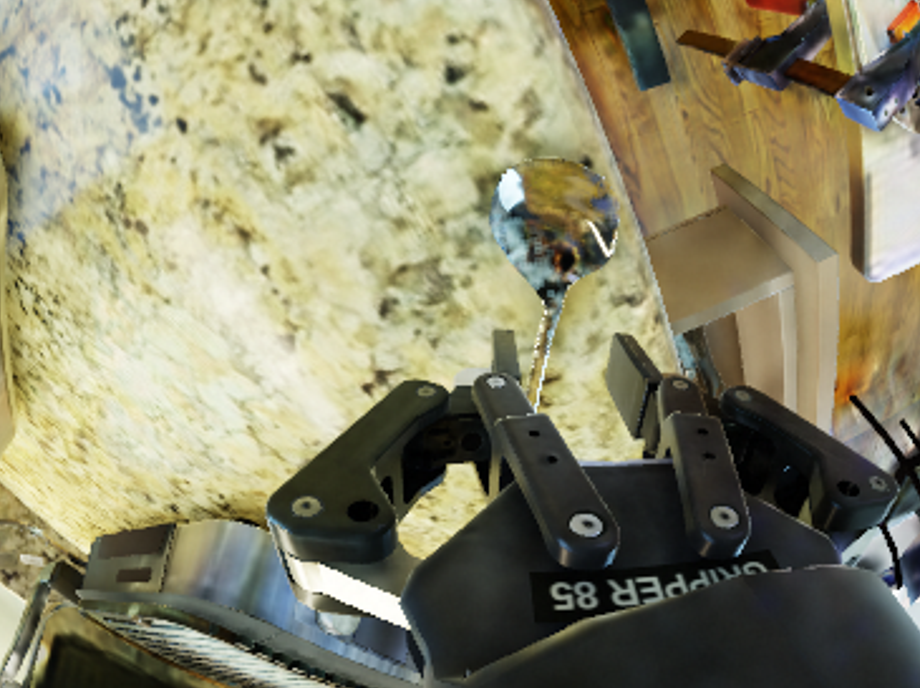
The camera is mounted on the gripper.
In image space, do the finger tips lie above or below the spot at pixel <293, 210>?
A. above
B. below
B.

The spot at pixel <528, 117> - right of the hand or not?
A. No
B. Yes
A.

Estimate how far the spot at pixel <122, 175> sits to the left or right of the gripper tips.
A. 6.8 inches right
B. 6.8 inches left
B.

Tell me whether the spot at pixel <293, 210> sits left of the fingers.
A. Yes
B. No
A.

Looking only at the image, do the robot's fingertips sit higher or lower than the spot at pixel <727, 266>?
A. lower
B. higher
A.

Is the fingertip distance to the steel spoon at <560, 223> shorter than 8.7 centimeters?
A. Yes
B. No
A.

